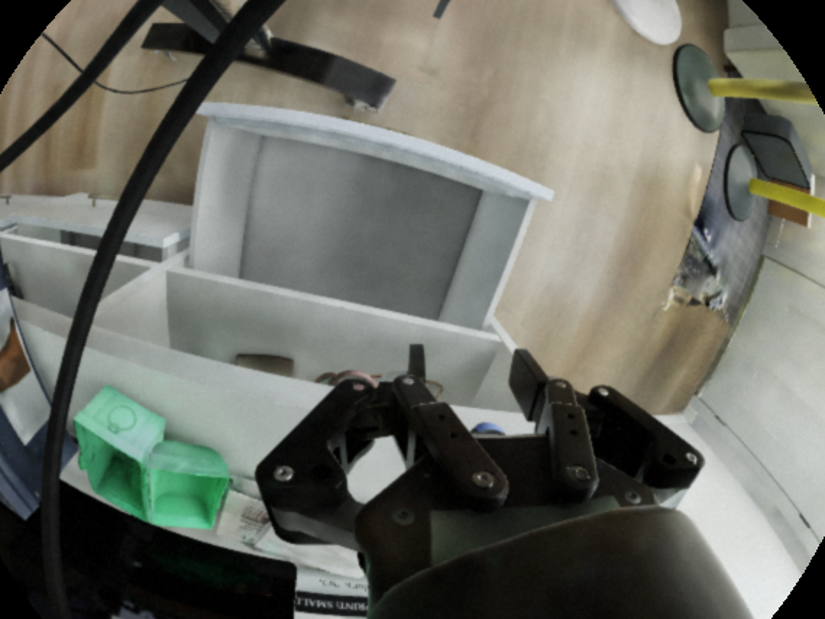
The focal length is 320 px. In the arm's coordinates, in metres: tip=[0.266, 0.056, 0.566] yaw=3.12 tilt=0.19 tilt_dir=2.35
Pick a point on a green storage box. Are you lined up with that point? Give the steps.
Green storage box: at (168, 473)
Going straight down, the gripper lands at: (395, 217)
Gap right in the image: about -0.269 m
Gap up in the image: about -0.168 m
Image right, in the arm's axes = (cos(yaw), sin(yaw)) = (cos(3.12), sin(3.12)) = (-1.000, 0.022)
Image up, in the arm's axes = (-sin(yaw), cos(yaw)) = (-0.022, -1.000)
Move = gap right * image right + gap up * image up = -0.269 * (-1.000, 0.022) + (-0.168) * (-0.022, -1.000) = (0.273, 0.162) m
Target = tip + move = (0.266, 0.056) + (0.273, 0.162) = (0.539, 0.218) m
Length of the move = sqrt(0.273^2 + 0.162^2) = 0.317 m
Lined up (within 0.02 m)? 0.317 >= 0.02, so no
